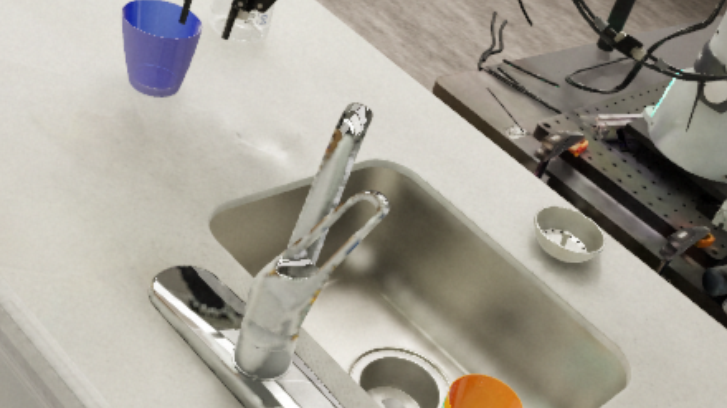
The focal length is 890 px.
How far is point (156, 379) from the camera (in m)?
0.678
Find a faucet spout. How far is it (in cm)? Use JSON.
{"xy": [319, 192], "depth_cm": 73.3}
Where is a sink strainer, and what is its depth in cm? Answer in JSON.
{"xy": [572, 240], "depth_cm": 101.2}
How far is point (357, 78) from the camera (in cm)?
111.5
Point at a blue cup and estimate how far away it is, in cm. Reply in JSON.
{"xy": [161, 73], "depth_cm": 91.5}
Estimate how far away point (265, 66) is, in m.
1.060
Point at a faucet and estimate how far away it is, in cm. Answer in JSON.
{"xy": [230, 336], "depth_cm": 71.2}
